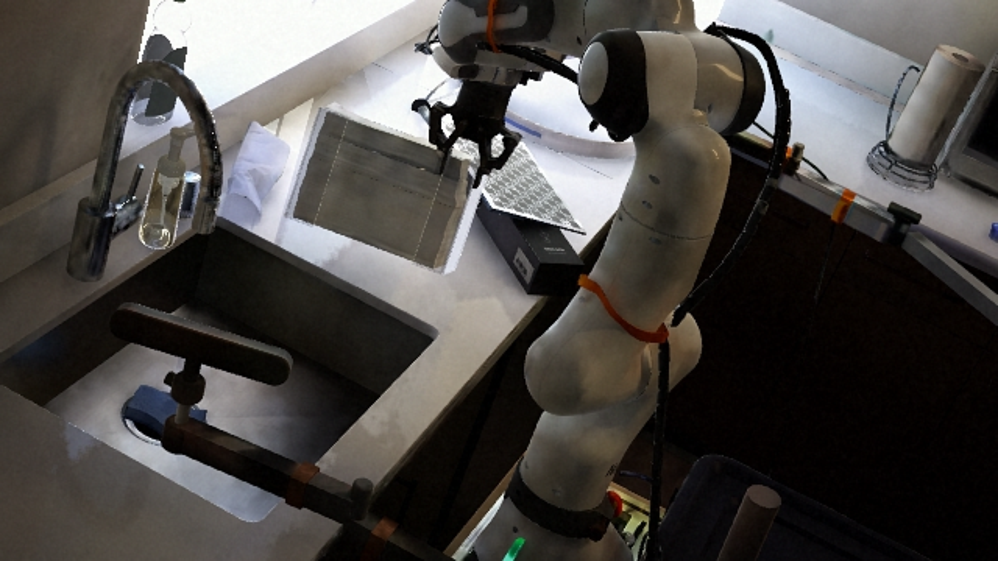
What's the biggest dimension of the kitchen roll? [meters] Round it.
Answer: 0.3 m
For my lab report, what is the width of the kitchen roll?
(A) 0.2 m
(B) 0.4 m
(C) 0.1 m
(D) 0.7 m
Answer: (C)
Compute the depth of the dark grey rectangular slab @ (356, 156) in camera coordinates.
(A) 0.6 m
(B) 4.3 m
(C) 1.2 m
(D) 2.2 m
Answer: (D)
